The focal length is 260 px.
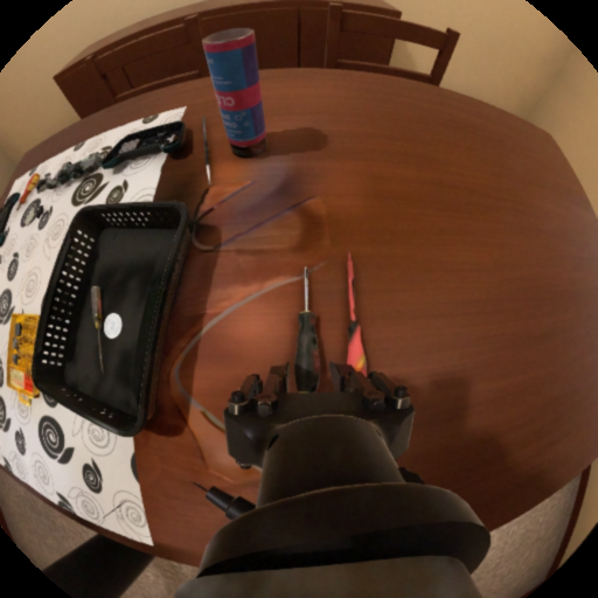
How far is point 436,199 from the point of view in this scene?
1.002ft

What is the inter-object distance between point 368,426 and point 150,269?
29.0 centimetres

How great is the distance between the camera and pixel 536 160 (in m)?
0.354

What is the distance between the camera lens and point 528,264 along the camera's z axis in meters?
0.283

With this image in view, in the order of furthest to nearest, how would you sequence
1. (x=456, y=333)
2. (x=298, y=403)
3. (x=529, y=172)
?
(x=529, y=172) → (x=456, y=333) → (x=298, y=403)

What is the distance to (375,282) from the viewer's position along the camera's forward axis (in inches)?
10.77

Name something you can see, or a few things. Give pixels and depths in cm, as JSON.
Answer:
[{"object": "chair", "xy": [334, 21], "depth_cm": 40.2}, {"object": "controller circuit board", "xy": [69, 175], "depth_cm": 32.0}, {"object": "black plastic basket", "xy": [137, 262], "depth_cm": 27.5}]

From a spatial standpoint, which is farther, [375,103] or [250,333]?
[375,103]

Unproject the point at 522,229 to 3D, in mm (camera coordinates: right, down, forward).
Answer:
(364, -113, 299)

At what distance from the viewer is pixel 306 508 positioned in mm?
33

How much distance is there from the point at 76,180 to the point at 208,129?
0.284 metres

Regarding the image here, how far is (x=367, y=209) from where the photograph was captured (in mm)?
298

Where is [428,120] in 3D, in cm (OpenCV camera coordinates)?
(23.8, -32.9, 35.6)

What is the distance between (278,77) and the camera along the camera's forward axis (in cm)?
38.8

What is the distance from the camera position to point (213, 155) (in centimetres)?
32.4

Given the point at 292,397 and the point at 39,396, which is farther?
the point at 39,396

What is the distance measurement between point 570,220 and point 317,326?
1.970 feet

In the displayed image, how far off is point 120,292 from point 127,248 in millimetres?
60
